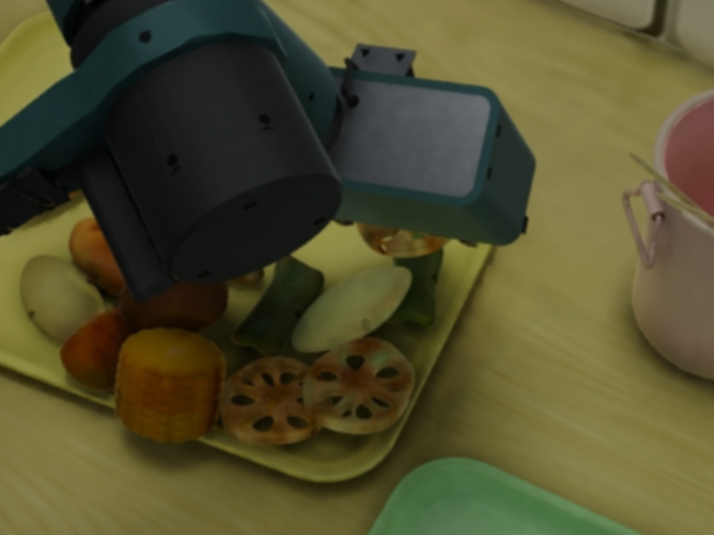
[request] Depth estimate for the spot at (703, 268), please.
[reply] Estimated at 66.4cm.
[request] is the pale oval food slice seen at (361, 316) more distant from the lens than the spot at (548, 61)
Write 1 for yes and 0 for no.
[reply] 0
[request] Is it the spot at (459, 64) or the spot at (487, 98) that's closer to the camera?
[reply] The spot at (487, 98), it seems.
